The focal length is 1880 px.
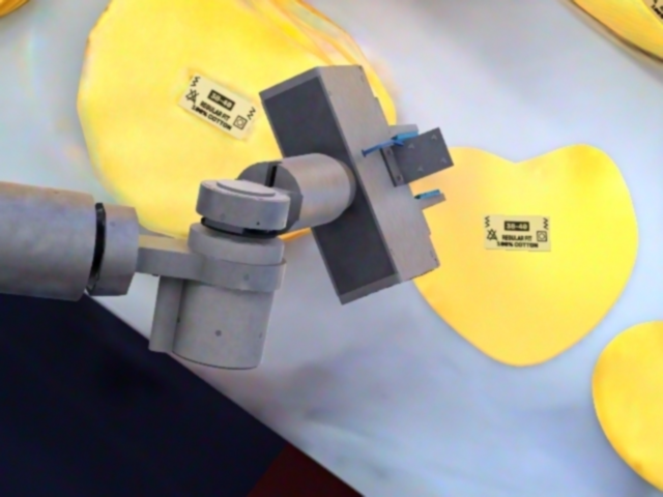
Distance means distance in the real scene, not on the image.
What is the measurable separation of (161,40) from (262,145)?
10.8 cm

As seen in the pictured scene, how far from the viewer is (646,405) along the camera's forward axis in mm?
1410

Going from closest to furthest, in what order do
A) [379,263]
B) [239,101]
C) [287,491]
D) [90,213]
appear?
[90,213] < [379,263] < [239,101] < [287,491]

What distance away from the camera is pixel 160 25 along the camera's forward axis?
1.366 meters

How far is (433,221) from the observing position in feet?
4.657

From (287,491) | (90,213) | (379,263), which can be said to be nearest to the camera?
(90,213)

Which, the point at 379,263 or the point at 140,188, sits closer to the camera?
the point at 379,263

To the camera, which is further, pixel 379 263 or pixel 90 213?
pixel 379 263

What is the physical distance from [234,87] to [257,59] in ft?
0.086

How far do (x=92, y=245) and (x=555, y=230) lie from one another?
20.20 inches

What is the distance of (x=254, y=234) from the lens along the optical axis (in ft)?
3.380

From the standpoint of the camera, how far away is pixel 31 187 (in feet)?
3.285

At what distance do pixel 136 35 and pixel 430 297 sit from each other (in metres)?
0.294

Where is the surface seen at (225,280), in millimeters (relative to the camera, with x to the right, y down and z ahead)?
(-58, 17, 1023)

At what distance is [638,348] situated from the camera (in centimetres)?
141.0

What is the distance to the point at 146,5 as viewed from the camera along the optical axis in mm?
1367

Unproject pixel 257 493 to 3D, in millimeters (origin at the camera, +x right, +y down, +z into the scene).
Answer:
(-74, 244, 1870)

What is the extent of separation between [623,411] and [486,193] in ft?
0.635

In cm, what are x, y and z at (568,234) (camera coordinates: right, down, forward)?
(17.8, -1.1, 141.3)

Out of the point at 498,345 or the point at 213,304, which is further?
the point at 498,345

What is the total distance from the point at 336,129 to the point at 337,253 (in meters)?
0.077

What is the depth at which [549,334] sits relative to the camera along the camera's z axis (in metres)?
1.414

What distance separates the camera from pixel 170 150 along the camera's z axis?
1362 millimetres
